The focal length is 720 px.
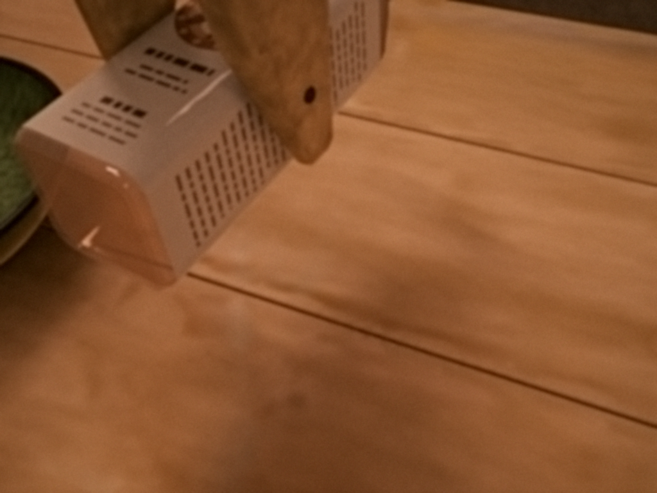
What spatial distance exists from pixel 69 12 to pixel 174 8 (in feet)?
1.104

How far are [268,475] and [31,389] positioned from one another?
12.2 cm

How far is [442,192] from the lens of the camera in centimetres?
40.9

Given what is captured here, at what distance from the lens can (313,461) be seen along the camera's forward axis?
30.7 cm

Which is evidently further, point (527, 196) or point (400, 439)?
point (527, 196)

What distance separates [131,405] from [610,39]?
394 mm

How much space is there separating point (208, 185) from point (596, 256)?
221mm

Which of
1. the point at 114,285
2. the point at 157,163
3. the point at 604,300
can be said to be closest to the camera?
the point at 157,163

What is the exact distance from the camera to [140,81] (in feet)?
0.798

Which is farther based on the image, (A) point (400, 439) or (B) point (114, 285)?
(B) point (114, 285)

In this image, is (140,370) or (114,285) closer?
(140,370)

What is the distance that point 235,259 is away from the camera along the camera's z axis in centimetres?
38.4

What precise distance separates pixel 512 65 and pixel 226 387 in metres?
0.294

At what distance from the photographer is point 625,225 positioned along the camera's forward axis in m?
0.385

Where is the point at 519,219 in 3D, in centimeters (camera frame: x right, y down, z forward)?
(10.3, -1.4, 39.2)

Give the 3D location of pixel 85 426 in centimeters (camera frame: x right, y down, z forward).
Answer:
(-10.9, 8.0, 32.4)

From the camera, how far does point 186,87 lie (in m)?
0.239

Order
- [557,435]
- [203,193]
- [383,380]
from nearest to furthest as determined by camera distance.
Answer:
[203,193], [557,435], [383,380]

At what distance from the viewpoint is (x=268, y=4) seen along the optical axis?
0.209 meters

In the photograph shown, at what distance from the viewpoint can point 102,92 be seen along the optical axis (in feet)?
0.790

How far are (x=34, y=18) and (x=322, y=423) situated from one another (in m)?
0.417

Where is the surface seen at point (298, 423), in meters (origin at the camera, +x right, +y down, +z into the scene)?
(-0.013, 0.078, 0.319)

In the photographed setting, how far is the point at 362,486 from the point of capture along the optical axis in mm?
298
